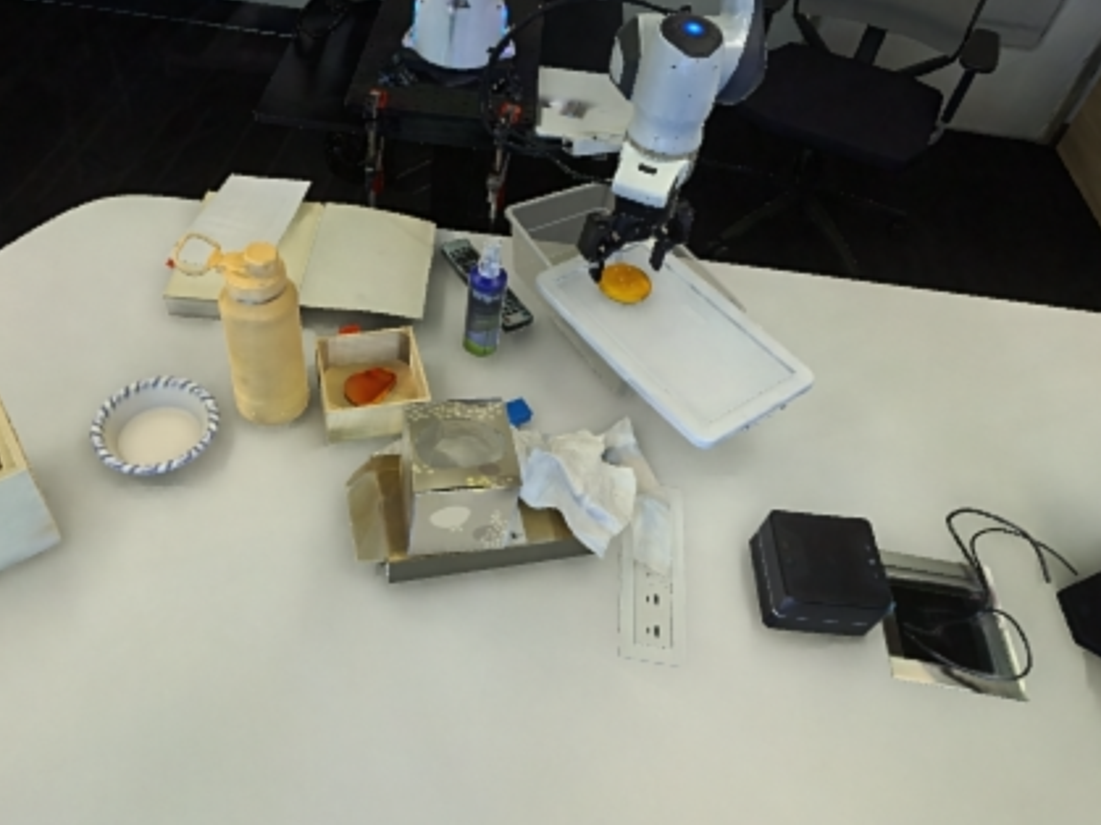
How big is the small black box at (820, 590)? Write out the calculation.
Physical size ≈ 13.0 cm
Edge pixels: (817, 633), (827, 515)
Apparent size = √((827 − 817)² + (633 − 515)²) = 118 px
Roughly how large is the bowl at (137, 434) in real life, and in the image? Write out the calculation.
Physical size ≈ 14.9 cm
Edge pixels: (92, 441), (217, 409)
Apparent size = √((217 − 92)² + (441 − 409)²) = 129 px
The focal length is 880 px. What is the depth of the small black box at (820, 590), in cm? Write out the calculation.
Distance = focal length × physical size ÷ apparent size = 880 × 13.0 ÷ 118 = 96.9 cm
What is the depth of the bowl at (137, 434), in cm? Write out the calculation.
Distance = focal length × physical size ÷ apparent size = 880 × 14.9 ÷ 129 = 101.6 cm
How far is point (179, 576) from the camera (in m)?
0.980
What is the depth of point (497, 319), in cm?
120.7
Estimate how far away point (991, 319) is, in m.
1.381
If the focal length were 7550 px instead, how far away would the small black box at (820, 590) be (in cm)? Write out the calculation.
Distance = focal length × physical size ÷ apparent size = 7550 × 13.0 ÷ 118 = 831.8 cm
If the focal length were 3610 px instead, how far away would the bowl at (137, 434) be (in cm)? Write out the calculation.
Distance = focal length × physical size ÷ apparent size = 3610 × 14.9 ÷ 129 = 417.0 cm
